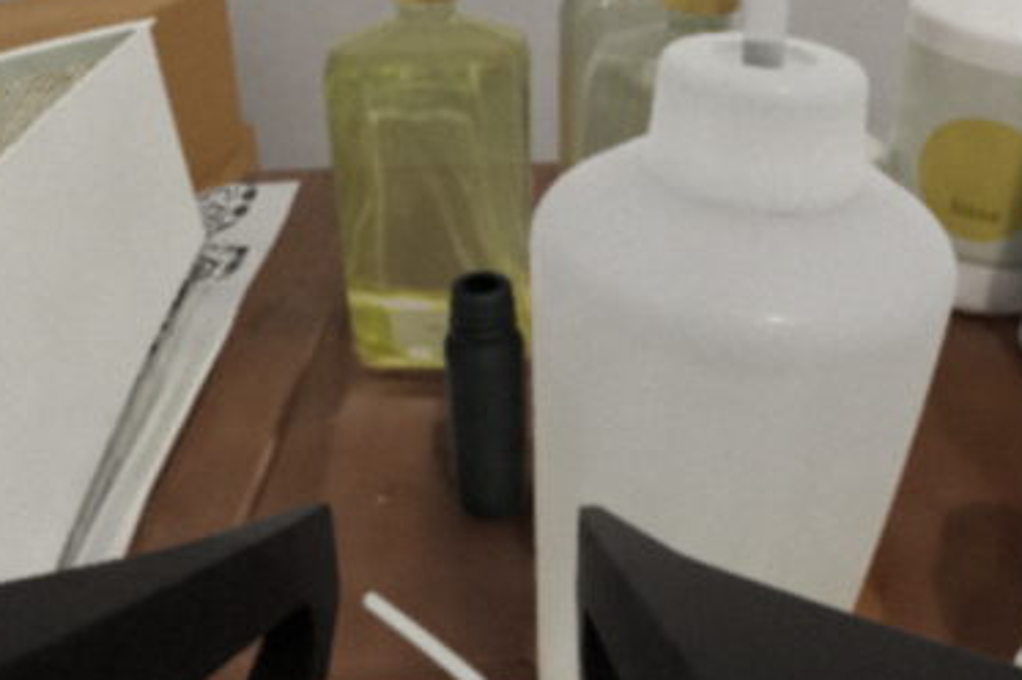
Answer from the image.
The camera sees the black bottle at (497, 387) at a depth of 25.3 centimeters.
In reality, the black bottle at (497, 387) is 2.3 centimeters wide.
